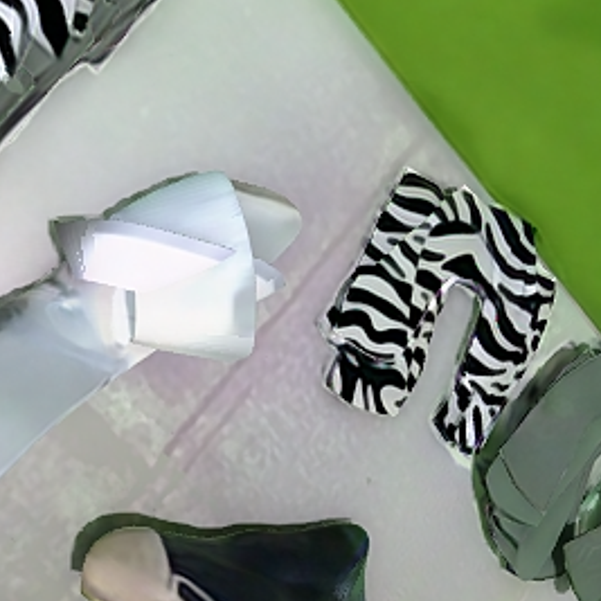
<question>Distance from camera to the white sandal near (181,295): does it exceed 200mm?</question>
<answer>yes</answer>
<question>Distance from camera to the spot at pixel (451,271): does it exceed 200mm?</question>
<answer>yes</answer>
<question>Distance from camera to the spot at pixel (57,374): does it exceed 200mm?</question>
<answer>yes</answer>
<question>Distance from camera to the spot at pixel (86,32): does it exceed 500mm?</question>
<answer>no</answer>
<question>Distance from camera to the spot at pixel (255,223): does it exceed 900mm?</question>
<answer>no</answer>
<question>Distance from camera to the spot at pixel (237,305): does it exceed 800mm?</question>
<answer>no</answer>
